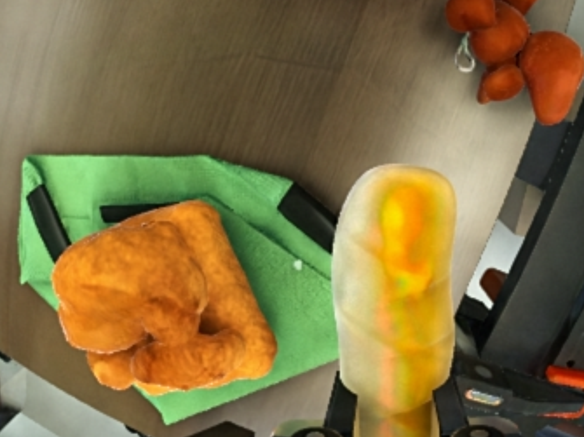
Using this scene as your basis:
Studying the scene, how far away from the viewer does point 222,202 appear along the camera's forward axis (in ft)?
0.83

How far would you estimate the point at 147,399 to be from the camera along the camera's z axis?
308 millimetres

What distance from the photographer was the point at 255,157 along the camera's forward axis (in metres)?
0.25

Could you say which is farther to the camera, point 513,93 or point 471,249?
point 471,249

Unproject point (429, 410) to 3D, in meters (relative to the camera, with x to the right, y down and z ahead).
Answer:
(0.035, 0.054, 0.119)

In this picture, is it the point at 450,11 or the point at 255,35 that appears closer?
the point at 450,11

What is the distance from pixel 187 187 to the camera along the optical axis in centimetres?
25.6

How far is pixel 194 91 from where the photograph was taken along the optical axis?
0.803ft

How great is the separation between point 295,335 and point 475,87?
0.17 meters

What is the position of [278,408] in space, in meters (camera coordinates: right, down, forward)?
(-0.013, 0.124, 0.292)

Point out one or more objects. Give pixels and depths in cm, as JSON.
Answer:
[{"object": "orange plush toy", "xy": [154, 305], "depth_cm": 20.6}, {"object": "toy bread bun", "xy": [396, 230], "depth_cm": 11.3}]

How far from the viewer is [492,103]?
0.727 ft

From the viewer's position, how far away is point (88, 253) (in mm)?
202

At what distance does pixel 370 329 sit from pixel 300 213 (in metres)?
0.13

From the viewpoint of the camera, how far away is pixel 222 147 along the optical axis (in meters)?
0.25

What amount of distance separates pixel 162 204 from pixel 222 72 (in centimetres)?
7.8

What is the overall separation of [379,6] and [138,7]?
135mm
